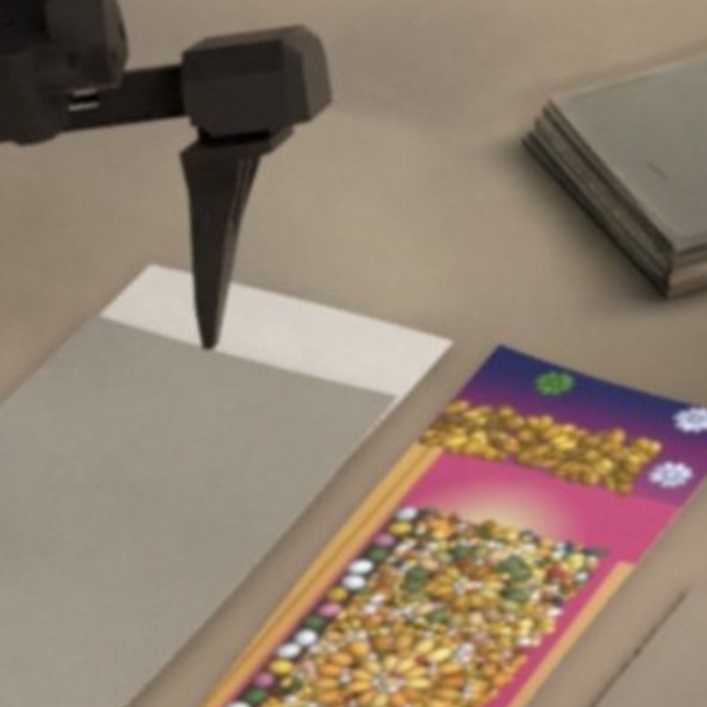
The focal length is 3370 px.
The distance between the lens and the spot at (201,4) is 1.52 meters.
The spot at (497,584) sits 1.15 meters from the camera.
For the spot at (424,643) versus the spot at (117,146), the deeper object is the spot at (117,146).
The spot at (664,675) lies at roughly 1.10 meters from the camera.
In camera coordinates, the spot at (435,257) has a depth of 1.33 meters.
